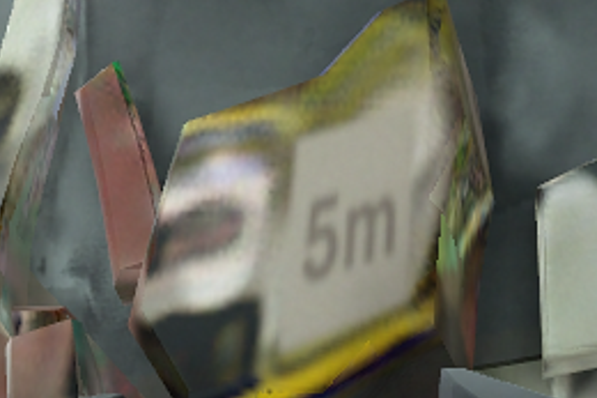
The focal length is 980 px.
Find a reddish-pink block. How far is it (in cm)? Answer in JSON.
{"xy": [125, 199], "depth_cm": 21.5}
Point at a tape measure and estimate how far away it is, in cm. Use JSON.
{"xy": [320, 224], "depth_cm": 18.4}
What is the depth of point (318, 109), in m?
0.193
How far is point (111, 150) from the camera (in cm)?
22.0
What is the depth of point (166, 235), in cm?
18.4
